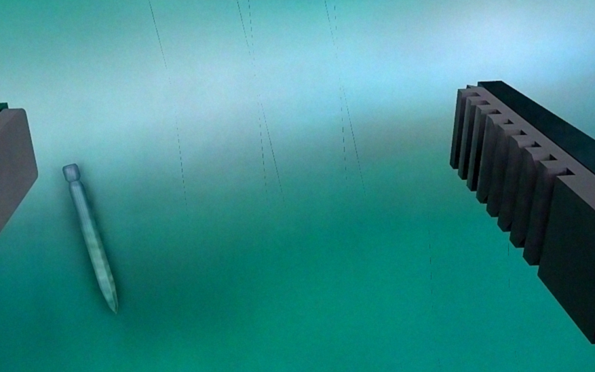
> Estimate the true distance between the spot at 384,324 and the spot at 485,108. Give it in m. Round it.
0.13 metres
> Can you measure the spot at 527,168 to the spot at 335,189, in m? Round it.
0.13 metres
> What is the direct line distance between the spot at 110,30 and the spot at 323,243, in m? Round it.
0.09 metres
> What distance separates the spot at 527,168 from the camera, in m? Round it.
0.07 metres
